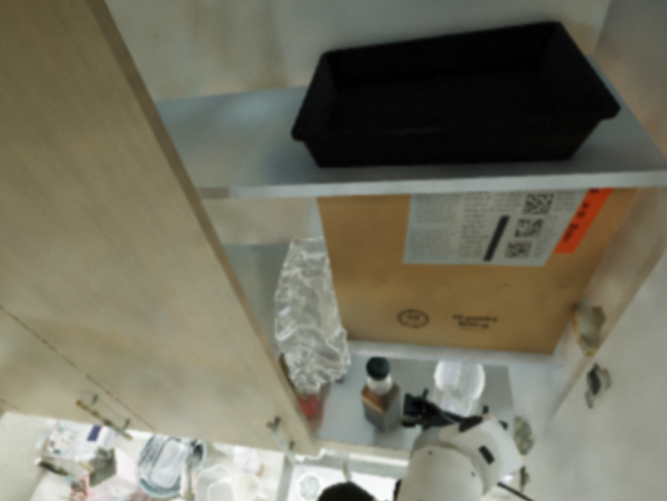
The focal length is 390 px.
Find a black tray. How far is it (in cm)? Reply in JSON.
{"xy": [367, 122], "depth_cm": 44.6}
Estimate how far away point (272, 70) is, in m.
0.548
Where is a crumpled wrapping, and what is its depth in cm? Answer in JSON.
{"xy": [308, 317], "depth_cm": 54.4}
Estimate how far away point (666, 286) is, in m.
0.299
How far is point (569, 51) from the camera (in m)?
0.381
